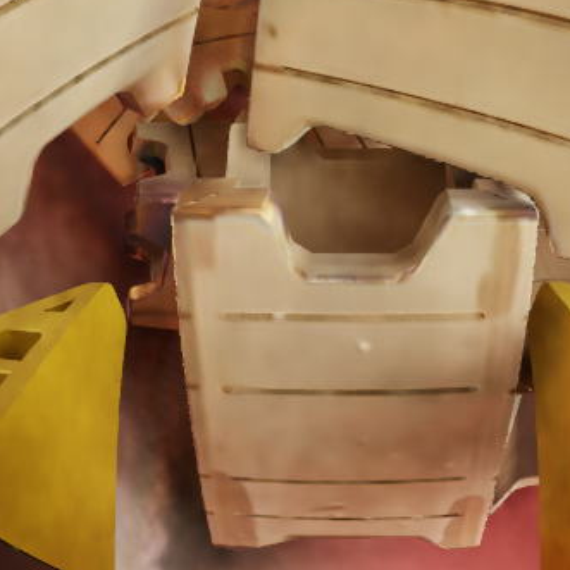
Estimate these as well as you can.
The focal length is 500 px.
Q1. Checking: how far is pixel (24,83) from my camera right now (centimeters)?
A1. 6.5

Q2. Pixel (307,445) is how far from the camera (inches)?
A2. 4.3

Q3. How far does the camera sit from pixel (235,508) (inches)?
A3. 5.1

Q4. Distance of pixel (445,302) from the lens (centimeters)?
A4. 8.5

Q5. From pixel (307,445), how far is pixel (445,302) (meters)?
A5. 0.047

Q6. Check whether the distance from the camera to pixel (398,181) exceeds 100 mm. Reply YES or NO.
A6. YES

